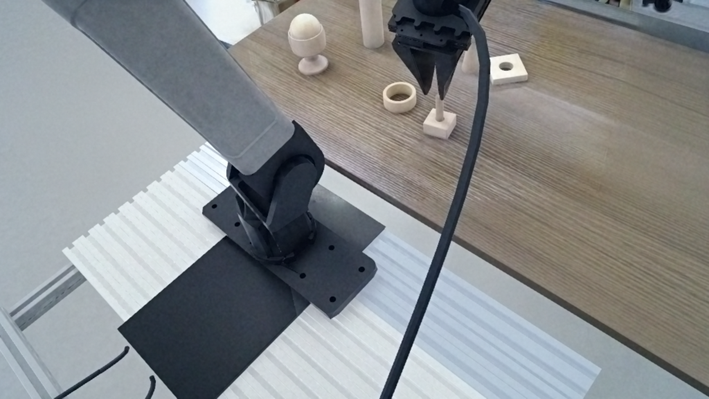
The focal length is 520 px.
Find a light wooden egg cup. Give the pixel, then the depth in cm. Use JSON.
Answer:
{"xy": [318, 63], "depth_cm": 70.5}

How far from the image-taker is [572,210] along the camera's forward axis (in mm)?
517

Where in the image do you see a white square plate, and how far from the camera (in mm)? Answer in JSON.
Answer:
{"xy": [496, 64], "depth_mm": 658}

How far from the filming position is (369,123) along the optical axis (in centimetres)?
63.2

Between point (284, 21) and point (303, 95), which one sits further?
point (284, 21)

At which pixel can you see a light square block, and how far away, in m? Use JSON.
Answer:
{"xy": [428, 127], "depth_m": 0.599}

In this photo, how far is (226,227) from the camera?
0.545 meters

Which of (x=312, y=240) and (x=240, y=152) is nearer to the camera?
(x=240, y=152)

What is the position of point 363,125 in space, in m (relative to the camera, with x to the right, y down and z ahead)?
(0.011, -0.090, 0.632)

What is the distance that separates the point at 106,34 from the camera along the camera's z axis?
28.5 centimetres

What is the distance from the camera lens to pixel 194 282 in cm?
52.2

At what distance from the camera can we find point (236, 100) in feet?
1.200

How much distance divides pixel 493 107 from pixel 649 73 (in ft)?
0.630

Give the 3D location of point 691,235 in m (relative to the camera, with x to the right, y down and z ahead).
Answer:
(0.312, 0.033, 0.483)

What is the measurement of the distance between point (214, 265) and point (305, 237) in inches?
4.08

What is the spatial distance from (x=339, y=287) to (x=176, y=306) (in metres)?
0.164

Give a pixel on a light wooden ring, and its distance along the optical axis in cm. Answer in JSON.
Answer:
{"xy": [399, 86], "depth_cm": 65.0}

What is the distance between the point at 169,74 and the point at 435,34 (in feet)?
0.812

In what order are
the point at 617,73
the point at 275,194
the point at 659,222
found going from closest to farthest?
the point at 275,194, the point at 659,222, the point at 617,73

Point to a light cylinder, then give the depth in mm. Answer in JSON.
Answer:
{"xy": [373, 20], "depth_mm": 692}

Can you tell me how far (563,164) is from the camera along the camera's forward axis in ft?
1.819

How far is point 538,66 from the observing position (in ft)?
2.162
